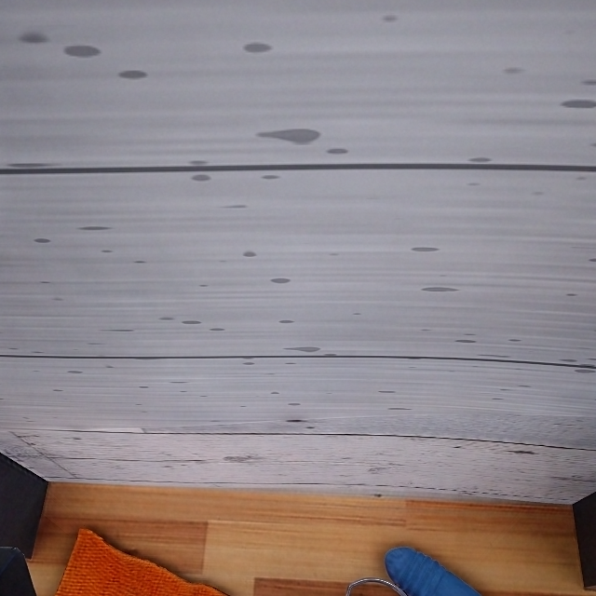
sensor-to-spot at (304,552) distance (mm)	379
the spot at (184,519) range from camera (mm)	390
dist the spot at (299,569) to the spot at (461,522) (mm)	101
